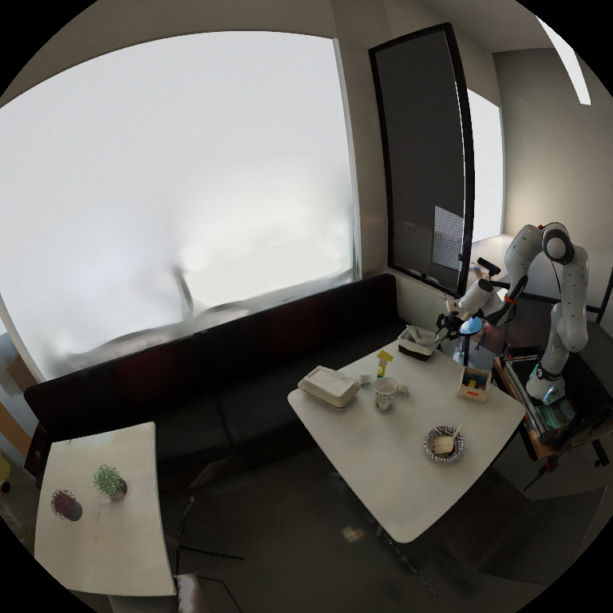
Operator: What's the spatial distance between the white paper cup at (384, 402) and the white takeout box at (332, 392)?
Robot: 20 cm
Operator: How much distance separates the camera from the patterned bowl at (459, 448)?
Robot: 66 cm
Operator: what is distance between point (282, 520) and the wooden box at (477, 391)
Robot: 122 cm
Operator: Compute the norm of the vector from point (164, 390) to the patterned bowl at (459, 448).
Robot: 153 cm
